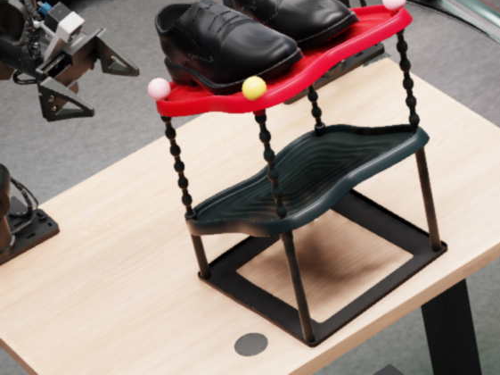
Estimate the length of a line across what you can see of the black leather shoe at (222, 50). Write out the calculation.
Actual size ≈ 11.0 cm
Opposite edges: (204, 88), (240, 13)
Size in pixels = sqrt((240 - 204)^2 + (88 - 13)^2) = 83 px
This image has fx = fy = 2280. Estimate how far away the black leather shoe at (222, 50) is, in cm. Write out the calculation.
Depth = focal length * actual size / size in pixels = 2280 * 11.0 / 83 = 302.2 cm
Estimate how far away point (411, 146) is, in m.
3.10
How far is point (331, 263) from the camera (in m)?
3.28
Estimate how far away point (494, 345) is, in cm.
410.4
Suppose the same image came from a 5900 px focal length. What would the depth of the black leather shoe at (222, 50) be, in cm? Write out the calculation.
Depth = focal length * actual size / size in pixels = 5900 * 11.0 / 83 = 781.9 cm
